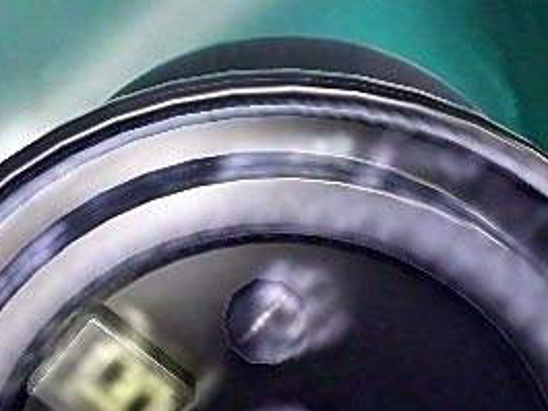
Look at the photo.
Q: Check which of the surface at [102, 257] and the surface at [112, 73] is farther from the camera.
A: The surface at [112, 73]
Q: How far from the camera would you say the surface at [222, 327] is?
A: 10.3 cm
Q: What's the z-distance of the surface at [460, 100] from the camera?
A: 15.6 cm
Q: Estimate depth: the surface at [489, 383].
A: 10.3 cm
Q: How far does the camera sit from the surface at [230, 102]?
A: 9.6 cm
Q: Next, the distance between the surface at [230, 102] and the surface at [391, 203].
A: 1.5 cm
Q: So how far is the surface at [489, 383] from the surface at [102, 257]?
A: 3.2 cm
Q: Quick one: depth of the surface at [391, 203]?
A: 9.9 cm
